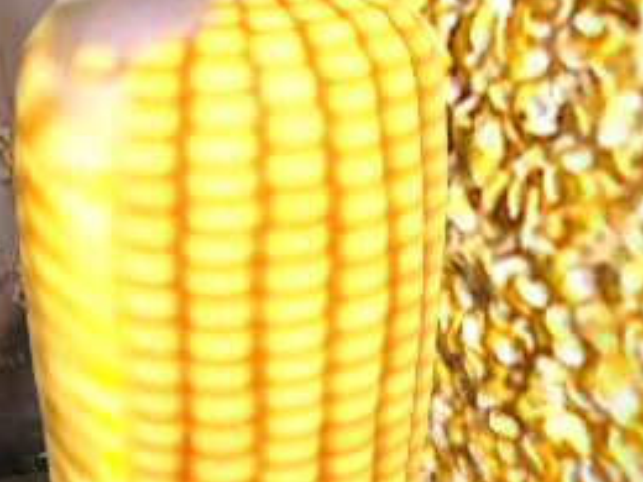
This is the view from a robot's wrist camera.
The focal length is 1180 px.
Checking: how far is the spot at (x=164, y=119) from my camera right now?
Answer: 0.13 m
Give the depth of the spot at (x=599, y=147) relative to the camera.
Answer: 0.30 m
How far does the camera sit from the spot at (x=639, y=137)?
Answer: 0.29 m
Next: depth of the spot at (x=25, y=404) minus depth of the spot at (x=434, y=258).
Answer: 0.59 m
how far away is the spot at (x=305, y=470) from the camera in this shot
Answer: 0.15 m
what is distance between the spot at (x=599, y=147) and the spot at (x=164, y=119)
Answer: 0.19 m
